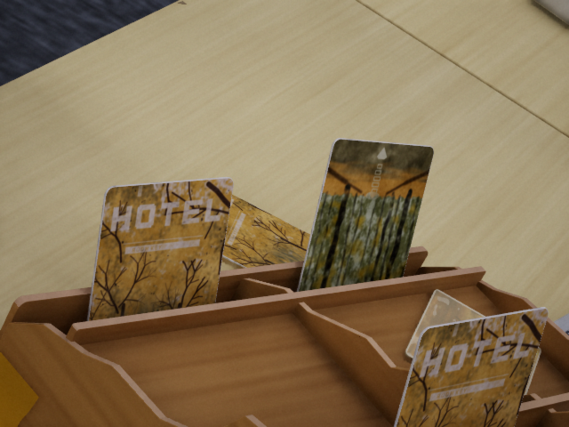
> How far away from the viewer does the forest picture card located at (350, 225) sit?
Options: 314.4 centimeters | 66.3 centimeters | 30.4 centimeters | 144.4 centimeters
66.3 centimeters
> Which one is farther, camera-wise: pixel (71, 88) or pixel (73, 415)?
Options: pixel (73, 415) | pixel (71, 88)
pixel (71, 88)
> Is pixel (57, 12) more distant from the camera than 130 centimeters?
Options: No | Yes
Yes
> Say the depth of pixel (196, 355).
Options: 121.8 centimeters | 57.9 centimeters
57.9 centimeters
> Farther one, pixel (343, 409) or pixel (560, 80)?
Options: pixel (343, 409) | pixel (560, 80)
pixel (560, 80)
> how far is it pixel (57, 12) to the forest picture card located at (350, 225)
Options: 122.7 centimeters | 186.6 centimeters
186.6 centimeters
